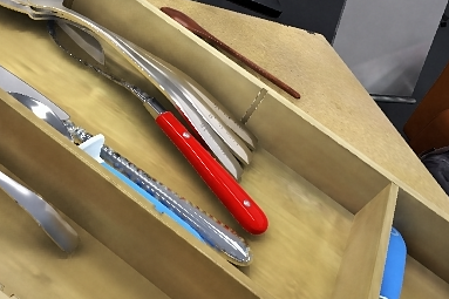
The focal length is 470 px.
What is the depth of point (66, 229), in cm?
19.9
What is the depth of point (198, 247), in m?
0.187
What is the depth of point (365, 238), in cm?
26.2
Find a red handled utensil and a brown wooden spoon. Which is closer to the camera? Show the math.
Red handled utensil: pixel (203, 162), depth ≈ 26.2 cm
Brown wooden spoon: pixel (177, 15), depth ≈ 65.4 cm
Comparison: 26.2 < 65.4
Closer: red handled utensil
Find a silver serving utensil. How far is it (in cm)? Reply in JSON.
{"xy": [242, 149], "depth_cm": 29.6}
